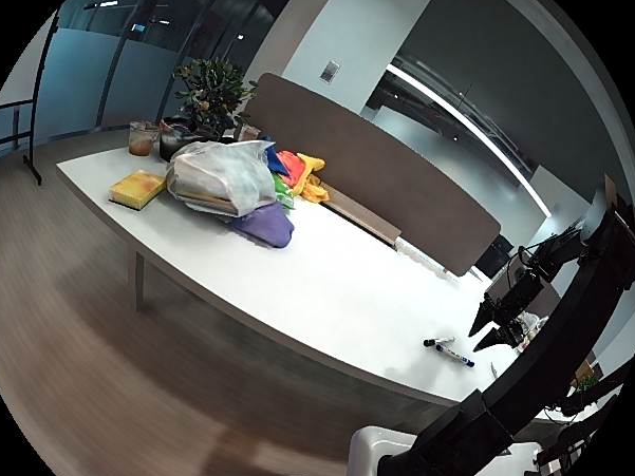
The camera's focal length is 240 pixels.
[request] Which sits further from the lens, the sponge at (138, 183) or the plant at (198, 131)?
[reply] the plant
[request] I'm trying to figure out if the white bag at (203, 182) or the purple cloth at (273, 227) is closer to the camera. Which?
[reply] the white bag
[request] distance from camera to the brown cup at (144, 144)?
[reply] 43.8 centimetres
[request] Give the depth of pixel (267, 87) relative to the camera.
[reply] 77.0 centimetres
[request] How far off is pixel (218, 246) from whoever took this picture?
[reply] 37.0 centimetres
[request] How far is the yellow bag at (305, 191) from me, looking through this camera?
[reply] 74.5 centimetres
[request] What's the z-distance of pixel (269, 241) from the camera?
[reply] 43.3 centimetres
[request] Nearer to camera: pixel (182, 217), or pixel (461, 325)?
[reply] pixel (182, 217)
